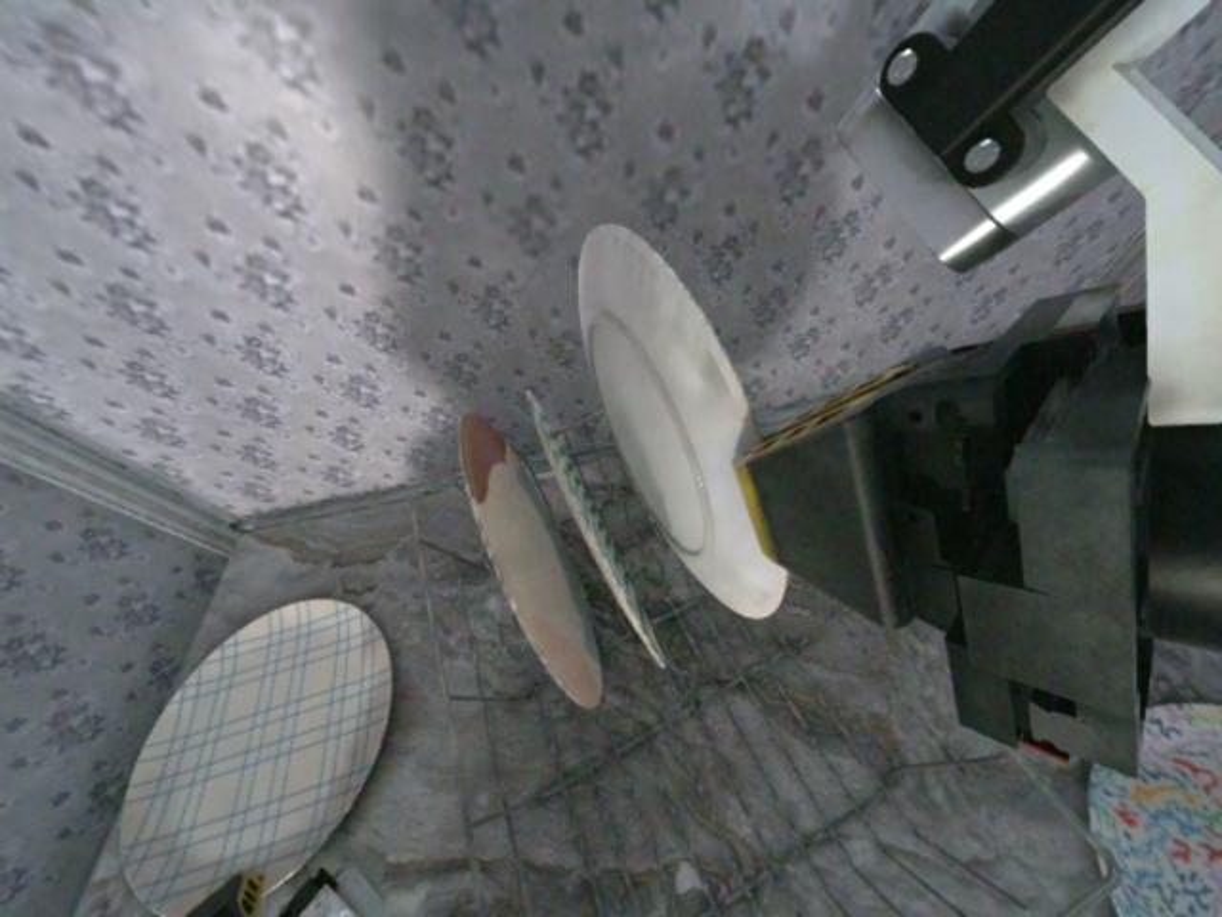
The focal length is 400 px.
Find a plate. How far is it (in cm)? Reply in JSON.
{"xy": [642, 344], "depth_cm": 18.9}
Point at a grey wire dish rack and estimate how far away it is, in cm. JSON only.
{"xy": [478, 881], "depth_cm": 24.0}
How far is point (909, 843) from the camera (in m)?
0.304
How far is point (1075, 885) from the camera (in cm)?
28.2
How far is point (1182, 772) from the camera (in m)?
0.304
